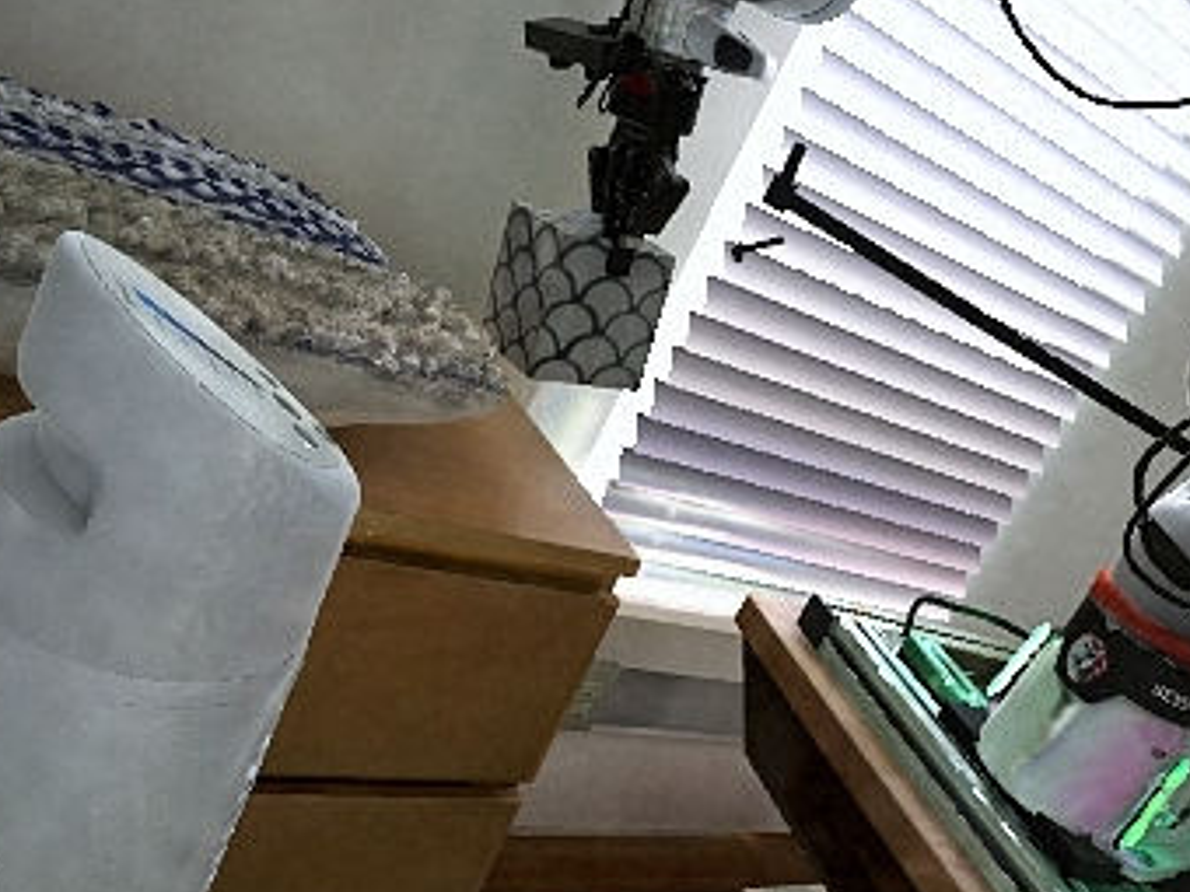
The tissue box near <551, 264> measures 15.6 cm across.
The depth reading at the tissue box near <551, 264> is 97.1 cm.
